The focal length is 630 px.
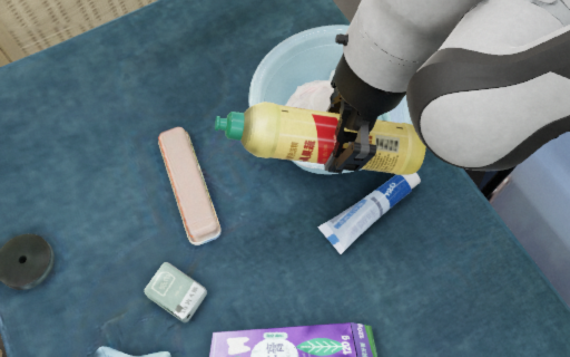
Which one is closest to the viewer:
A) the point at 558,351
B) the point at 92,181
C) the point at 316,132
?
the point at 316,132

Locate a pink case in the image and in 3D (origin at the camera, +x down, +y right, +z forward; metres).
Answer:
(173, 143), at (-0.055, -0.175, 0.976)

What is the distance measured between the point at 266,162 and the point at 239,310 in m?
0.238

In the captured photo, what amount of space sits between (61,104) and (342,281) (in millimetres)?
566

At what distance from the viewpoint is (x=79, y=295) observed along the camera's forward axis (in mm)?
896

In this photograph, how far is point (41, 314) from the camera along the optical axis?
2.909 ft

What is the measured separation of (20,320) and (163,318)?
205mm

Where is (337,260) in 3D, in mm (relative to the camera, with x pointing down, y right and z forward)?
(116, 75, 889)

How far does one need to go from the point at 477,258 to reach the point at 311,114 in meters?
0.344

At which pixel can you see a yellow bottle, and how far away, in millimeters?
(284, 137), 692 millimeters

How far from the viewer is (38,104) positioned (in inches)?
42.02

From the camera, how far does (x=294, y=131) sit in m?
0.693

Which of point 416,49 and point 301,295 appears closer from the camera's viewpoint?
point 416,49

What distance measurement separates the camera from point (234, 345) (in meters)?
0.808

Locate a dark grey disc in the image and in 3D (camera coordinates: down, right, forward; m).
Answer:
[42, 259], at (0.117, -0.352, 0.909)

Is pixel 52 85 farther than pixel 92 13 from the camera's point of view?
No

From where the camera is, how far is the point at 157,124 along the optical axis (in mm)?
1028

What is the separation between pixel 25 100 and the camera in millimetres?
1073

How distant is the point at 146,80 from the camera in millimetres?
1073

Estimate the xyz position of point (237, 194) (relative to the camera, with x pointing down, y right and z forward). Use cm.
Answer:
(2.5, -7.2, 95.3)
